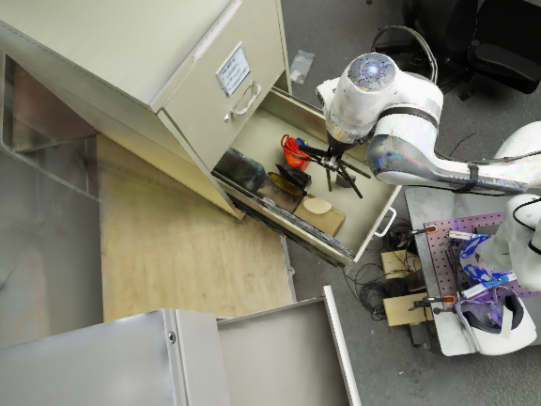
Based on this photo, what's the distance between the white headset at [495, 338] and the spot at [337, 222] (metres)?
0.65 m
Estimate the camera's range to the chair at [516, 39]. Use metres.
1.93 m
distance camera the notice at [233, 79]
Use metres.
0.82 m
